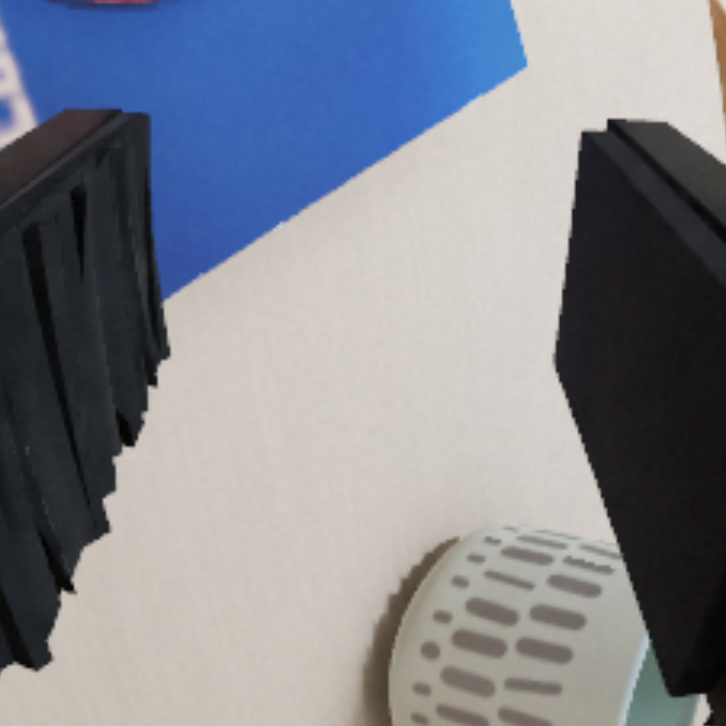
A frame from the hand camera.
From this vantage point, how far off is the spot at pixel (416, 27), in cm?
18.7 cm
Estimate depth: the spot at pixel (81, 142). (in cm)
6.3 cm
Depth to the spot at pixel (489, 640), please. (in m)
0.240 m
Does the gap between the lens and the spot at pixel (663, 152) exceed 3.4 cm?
yep
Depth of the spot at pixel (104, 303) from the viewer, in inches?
2.6 in
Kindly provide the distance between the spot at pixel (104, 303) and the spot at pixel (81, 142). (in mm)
14 mm
